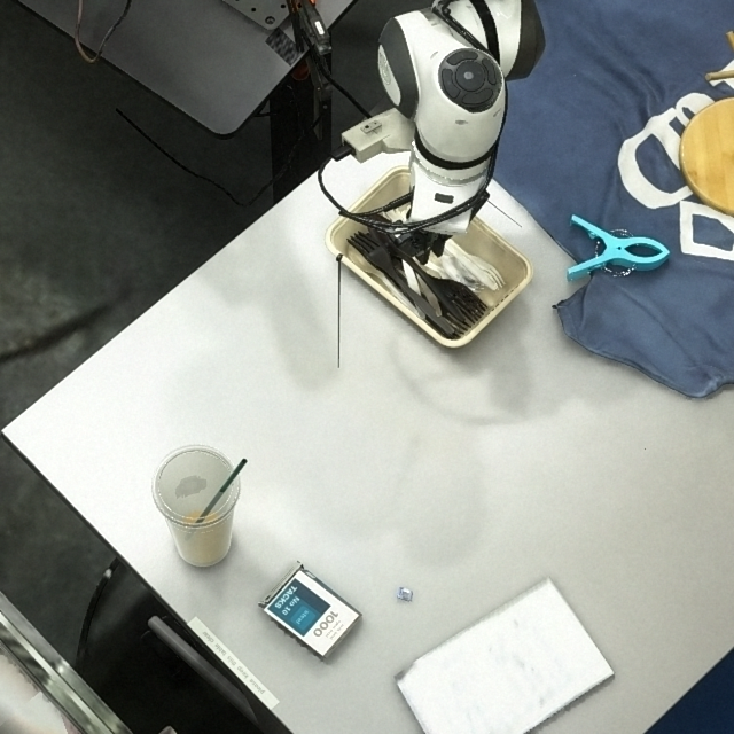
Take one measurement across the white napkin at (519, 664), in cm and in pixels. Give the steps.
True size ≈ 21.6 cm
Endpoints: (422, 729), (581, 623)
Size in pixels = √((581 − 422)² + (729 − 623)²) = 191 px
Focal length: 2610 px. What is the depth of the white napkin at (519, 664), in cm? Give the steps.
Distance = focal length × true size / size in pixels = 2610 × 21.6 / 191 = 295.2 cm
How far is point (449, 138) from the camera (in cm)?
274.2
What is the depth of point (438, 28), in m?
2.771
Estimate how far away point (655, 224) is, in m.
3.125
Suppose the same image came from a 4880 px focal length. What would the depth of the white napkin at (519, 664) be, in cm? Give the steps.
Distance = focal length × true size / size in pixels = 4880 × 21.6 / 191 = 551.9 cm
